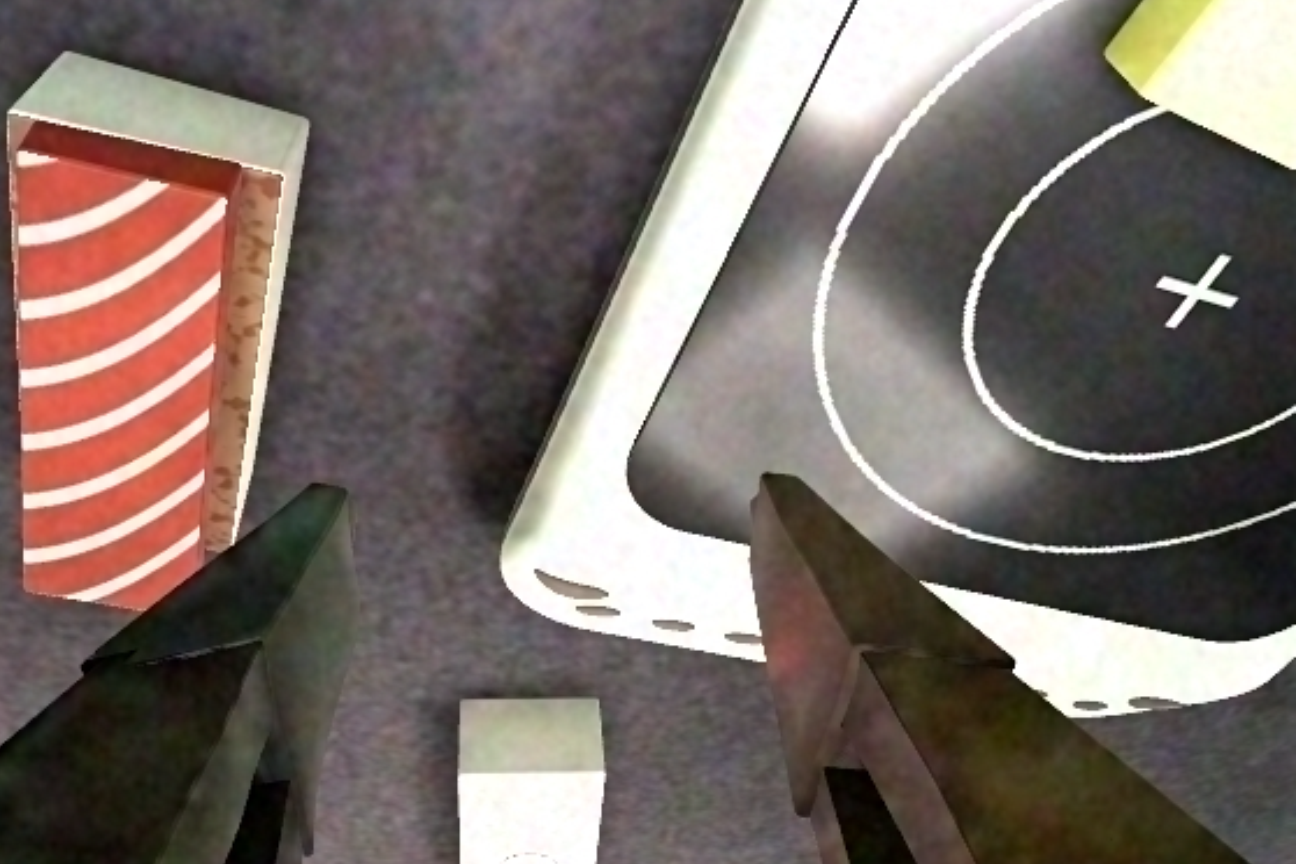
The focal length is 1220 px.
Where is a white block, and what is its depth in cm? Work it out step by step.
Location: (528, 839)
Edge pixels: (459, 822), (598, 822)
Size in pixels = 598 − 459 = 139 px
True size ≈ 3.0 cm
Depth = focal length × true size ÷ size in pixels = 1220 × 3.0 ÷ 139 = 26.3 cm
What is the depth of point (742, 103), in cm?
14.5
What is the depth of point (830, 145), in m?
0.147
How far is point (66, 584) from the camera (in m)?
0.190
